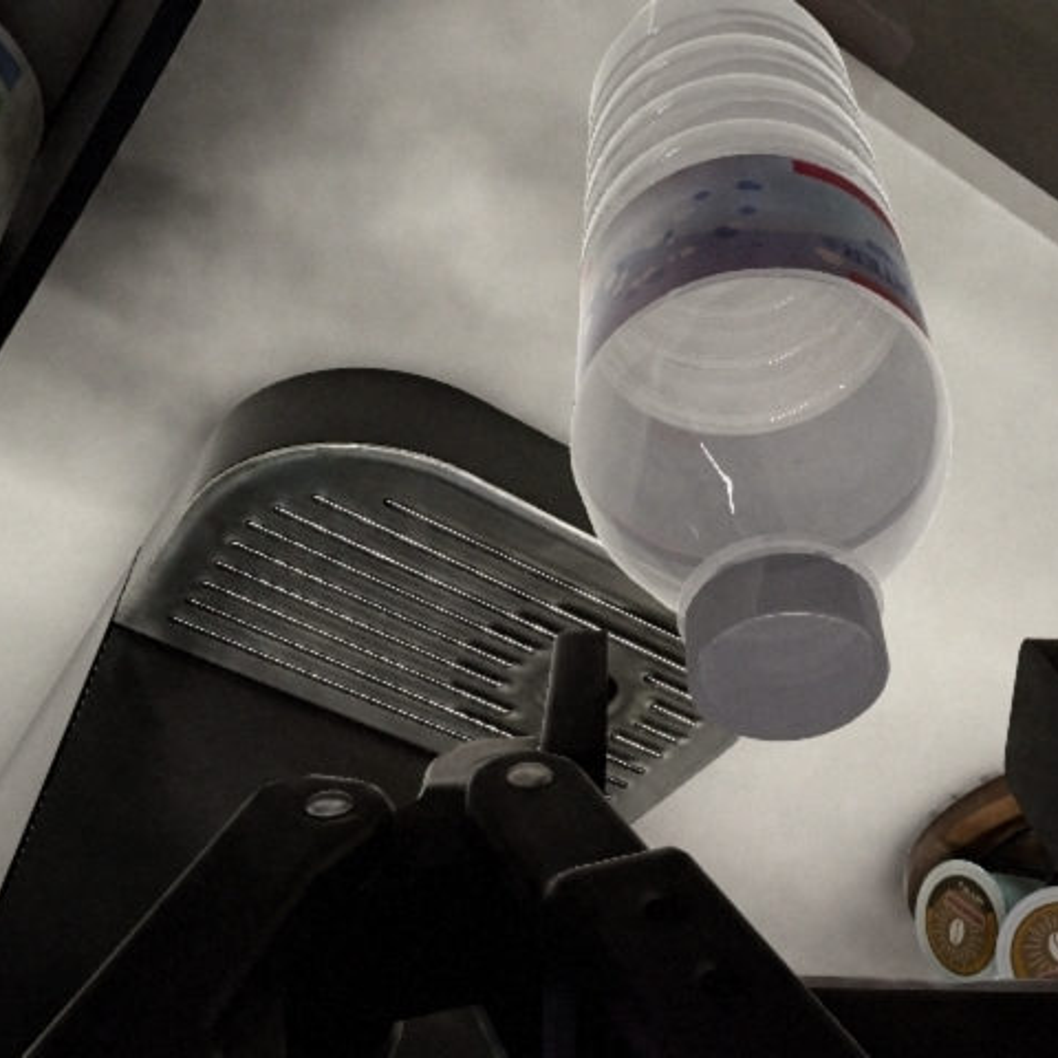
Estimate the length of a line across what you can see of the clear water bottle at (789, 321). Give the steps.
True span ≈ 5.8 cm
Endpoints: (579, 321), (925, 321)
Span in the image = 925 - 579 = 346 px
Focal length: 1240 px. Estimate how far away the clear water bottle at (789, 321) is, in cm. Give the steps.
Distance from the camera = focal length * true span / span in the image = 1240 * 5.8 / 346 = 20.8 cm
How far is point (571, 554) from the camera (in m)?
0.373
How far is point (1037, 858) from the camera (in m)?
0.526
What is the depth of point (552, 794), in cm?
11.7
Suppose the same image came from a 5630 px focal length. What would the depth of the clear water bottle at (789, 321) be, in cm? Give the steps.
Distance from the camera = focal length * true span / span in the image = 5630 * 5.8 / 346 = 94.4 cm
